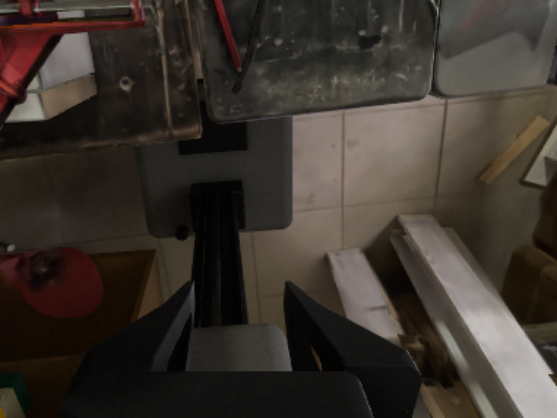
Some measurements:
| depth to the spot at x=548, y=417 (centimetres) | 98 |
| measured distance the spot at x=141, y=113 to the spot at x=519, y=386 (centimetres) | 110 |
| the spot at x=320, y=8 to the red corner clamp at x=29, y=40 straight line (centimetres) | 26 |
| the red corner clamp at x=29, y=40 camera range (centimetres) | 23 |
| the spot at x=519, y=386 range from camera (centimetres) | 103 |
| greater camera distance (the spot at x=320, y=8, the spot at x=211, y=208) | spot at x=211, y=208 |
